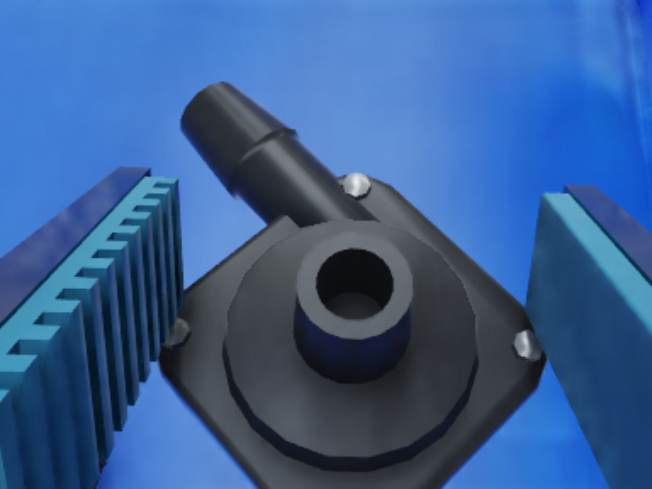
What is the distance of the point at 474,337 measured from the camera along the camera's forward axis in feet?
0.28

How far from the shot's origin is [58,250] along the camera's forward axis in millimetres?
63

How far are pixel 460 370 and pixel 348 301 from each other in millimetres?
15

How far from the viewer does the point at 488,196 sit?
25.7 centimetres

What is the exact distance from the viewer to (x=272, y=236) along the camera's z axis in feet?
0.32

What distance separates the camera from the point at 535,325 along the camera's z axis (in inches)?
3.32

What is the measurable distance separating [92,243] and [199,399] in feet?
0.10

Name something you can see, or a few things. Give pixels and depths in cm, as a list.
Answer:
- black pump [374, 401]: 8.2 cm

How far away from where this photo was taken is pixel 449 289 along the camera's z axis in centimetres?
8.9

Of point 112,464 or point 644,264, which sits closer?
point 644,264

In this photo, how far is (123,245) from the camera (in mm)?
65

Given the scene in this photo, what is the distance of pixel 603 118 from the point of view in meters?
0.27

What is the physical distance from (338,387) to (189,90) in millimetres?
217

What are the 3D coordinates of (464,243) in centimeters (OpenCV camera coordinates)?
(4.7, 0.0, 24.8)

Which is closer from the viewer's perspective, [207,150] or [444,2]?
[207,150]

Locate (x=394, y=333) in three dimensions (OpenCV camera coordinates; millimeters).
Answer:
(7, 9, 74)

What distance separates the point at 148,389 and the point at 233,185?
0.14 metres

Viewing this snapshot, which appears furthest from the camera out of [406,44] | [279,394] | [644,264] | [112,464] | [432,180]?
[406,44]
